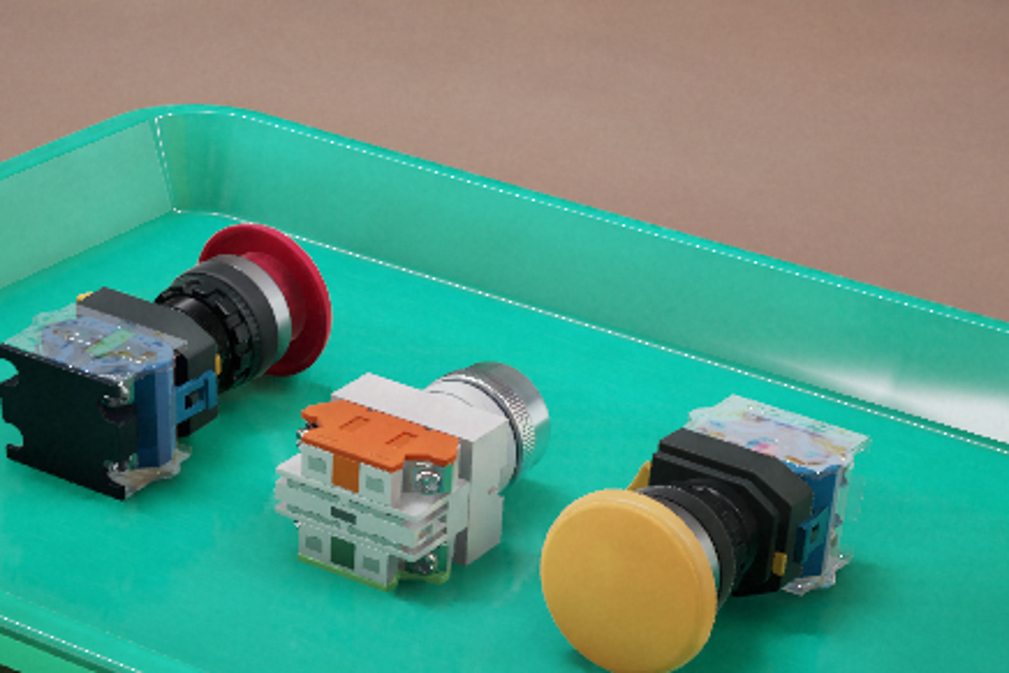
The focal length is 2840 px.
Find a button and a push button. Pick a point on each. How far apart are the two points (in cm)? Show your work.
Button: at (630, 602), depth ≈ 55.3 cm
Push button: at (177, 357), depth ≈ 62.6 cm
Gap in the image plane ≈ 10.8 cm
Depth gap = 62.6 − 55.3 = 7.3 cm
Distance = √(gap in the image plane² + depth gap²) = √(10.8² + 7.3²) = 13.0 cm
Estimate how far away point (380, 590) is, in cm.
58.9
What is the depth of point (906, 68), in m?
0.927
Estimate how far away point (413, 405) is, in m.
0.601
